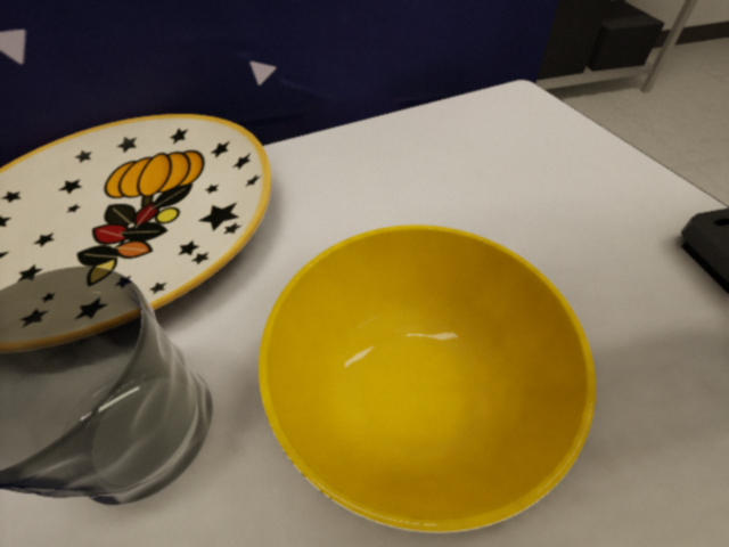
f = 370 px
Operator: Judging from the image, how far is the surface at (190,121) from the yellow bowl at pixel (427,365)?
Robot: ~0.281 metres
Operator: Does the glass container at pixel (63,398) appear closer to the camera than the surface at (414,511) in this picture?
Robot: No
Operator: Give the depth of the yellow bowl at pixel (427,365) relative to the camera.
Robot: ~0.179 metres
Operator: Report the depth value at the surface at (611,303).
Robot: ~0.202 metres
Operator: Can you tell how far the surface at (499,165) is from the camera?
Robot: ~0.286 metres
Operator: What's the z-distance of the surface at (190,121) from the camera?
Robot: ~0.311 metres
